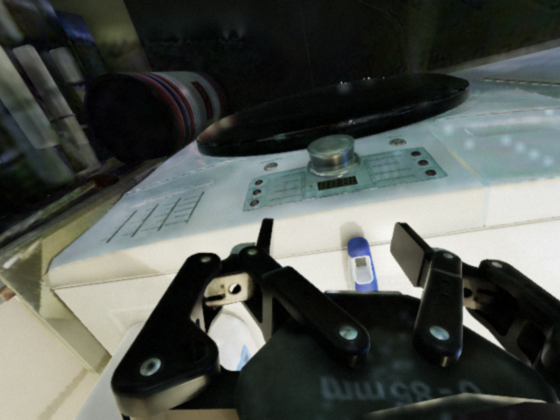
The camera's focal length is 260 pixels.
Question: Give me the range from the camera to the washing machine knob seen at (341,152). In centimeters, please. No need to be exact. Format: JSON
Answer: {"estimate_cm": 26}

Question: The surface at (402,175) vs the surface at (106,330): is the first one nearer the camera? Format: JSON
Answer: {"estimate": true}

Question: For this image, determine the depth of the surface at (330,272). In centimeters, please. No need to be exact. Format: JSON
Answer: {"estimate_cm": 27}

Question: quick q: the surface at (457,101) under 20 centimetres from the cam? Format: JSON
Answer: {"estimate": false}

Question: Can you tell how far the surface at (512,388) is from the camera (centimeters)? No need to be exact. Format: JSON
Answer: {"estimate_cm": 6}

